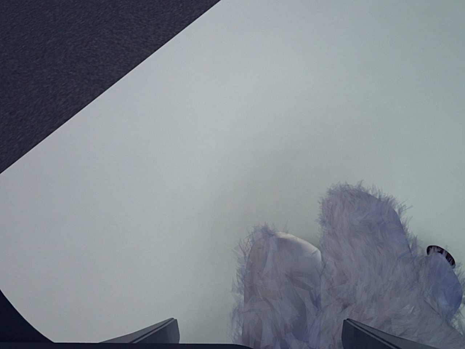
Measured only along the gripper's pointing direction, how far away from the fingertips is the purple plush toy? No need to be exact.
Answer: 2 in
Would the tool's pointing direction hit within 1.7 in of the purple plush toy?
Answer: no
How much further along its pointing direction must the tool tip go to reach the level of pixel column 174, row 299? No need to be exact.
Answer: 4 in
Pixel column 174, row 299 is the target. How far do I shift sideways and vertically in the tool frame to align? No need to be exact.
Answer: 2 in to the left and 4 in down
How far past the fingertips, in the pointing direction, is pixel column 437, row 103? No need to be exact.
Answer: 11 in
